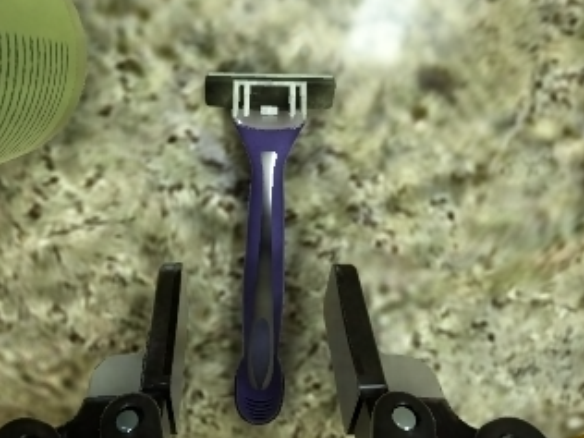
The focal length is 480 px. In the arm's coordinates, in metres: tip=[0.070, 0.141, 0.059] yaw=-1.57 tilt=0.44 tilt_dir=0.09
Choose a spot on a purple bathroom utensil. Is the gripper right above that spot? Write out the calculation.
Purple bathroom utensil: at (265, 261)
Spot straight below the gripper: (256, 270)
Gap right in the picture ≈ 0.003 m
Gap up in the picture ≈ 0.003 m
Picture right, in the arm's axes = (cos(yaw), sin(yaw)) = (cos(-1.57), sin(-1.57)) = (0.001, -1.000)
Picture up, in the arm's axes = (-sin(yaw), cos(yaw)) = (1.000, 0.001)
Move = gap right × picture right + gap up × picture up = 0.003 × (0.001, -1.000) + 0.003 × (1.000, 0.001) = (0.003, -0.003) m
Goal = tip + move = (0.070, 0.141) + (0.003, -0.003) = (0.073, 0.138) m
Distance to move = √(0.003² + (-0.003)²) = 0.004 m
Lined up (within 0.02 m)? 0.004 < 0.02, so yes
